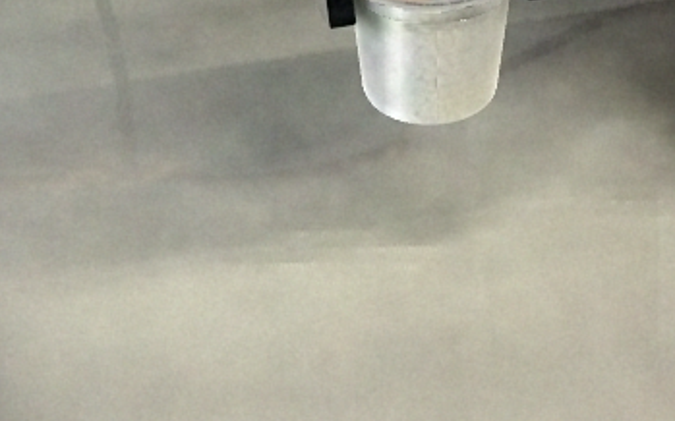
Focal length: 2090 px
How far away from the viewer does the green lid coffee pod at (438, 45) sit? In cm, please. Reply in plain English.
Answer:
Depth: 53.0 centimetres.
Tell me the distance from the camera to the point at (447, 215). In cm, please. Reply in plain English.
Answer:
Depth: 62.9 centimetres.
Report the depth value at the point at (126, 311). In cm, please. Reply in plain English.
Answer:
The depth is 59.8 centimetres.
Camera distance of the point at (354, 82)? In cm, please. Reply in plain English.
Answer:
Close to 71.0 centimetres.
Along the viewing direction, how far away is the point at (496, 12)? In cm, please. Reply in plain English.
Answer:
Maybe 53.3 centimetres.
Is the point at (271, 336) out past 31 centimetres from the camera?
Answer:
yes
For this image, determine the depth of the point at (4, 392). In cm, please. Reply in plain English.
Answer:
Its depth is about 56.8 centimetres.
